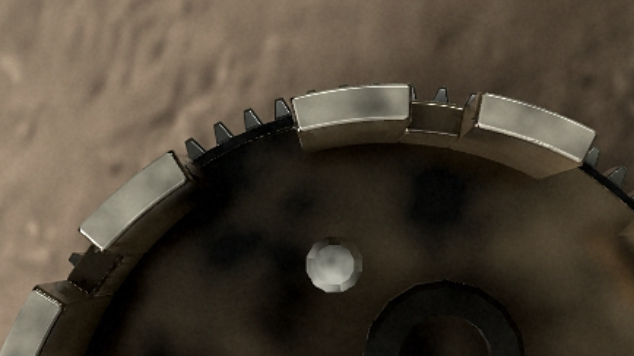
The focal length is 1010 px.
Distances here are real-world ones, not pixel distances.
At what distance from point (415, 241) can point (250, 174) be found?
0.027m

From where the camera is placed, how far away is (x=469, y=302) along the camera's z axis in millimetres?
147

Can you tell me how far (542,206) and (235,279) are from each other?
0.047 metres

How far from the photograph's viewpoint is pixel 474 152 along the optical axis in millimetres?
150

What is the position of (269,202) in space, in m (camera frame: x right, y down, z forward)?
(-0.007, 0.004, 0.153)

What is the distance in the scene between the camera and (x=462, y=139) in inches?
5.47

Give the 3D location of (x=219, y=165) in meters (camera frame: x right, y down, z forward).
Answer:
(-0.015, -0.002, 0.153)

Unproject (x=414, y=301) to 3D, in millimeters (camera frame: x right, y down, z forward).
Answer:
(14, 18, 147)

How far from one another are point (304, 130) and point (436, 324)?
42 mm

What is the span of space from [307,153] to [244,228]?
1.5 cm

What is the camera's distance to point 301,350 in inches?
5.95

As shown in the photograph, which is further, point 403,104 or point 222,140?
point 222,140

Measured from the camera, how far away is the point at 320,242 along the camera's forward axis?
15.2 cm

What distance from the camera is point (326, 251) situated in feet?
0.493

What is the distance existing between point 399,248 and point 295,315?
1.9 centimetres

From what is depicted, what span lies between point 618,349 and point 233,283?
0.058 m

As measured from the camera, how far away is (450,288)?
0.147 m

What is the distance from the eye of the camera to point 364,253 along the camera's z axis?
152 millimetres

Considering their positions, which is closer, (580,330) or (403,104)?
(403,104)

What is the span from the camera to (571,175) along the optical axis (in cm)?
15.2
